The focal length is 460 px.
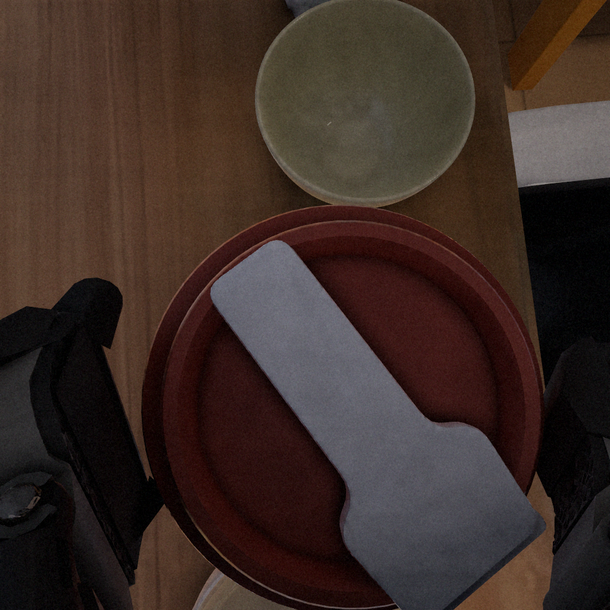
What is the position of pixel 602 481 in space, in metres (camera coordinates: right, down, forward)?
(0.050, 0.030, 0.077)

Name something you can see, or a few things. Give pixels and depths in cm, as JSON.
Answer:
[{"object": "pale green bowl", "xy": [390, 83], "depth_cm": 28.2}]

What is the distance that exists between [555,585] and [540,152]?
0.74 m

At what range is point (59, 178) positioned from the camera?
0.30 metres

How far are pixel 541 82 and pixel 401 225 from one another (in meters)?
1.24

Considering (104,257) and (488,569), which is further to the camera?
(104,257)

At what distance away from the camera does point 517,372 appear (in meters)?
0.08

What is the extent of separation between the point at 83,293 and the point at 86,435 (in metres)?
0.02

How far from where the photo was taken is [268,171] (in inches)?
11.87

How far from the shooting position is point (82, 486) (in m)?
0.07

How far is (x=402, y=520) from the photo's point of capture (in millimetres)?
78

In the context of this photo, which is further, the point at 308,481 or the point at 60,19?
the point at 60,19

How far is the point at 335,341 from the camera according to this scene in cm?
8.2

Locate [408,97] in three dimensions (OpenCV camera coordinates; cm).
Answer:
(6.3, -12.7, 28.1)

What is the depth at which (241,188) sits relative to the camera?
0.985ft

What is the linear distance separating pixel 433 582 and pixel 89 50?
0.36 m

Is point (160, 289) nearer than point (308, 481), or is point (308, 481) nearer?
point (308, 481)

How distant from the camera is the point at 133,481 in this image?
0.10 m
